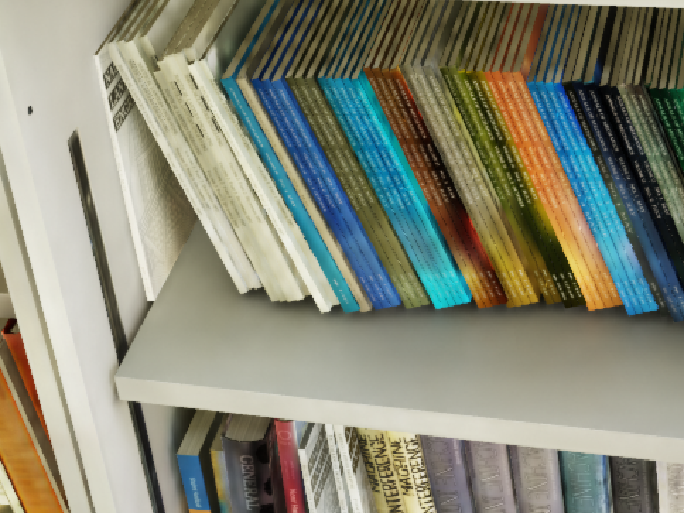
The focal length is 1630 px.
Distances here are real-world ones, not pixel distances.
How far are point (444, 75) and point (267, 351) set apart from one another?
0.271 m

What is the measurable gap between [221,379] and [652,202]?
14.37 inches

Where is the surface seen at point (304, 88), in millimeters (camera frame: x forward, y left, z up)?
(1232, 28, 127)

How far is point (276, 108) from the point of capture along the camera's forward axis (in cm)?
124.3

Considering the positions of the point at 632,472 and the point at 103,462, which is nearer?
the point at 103,462

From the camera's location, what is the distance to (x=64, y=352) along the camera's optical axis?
1.252 meters

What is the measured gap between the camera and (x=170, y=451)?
1.469 m

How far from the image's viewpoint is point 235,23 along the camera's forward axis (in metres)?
1.288

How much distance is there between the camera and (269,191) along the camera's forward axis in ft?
4.245

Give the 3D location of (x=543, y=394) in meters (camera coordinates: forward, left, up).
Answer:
(1.249, -0.155, -0.106)

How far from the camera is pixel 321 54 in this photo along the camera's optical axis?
4.108 ft

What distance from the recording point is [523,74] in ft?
3.953

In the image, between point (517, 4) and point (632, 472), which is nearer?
point (517, 4)

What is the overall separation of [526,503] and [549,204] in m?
0.333

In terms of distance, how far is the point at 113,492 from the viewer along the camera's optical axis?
134.5 centimetres

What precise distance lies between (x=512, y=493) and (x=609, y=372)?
0.814ft

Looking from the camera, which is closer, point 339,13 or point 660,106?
point 660,106
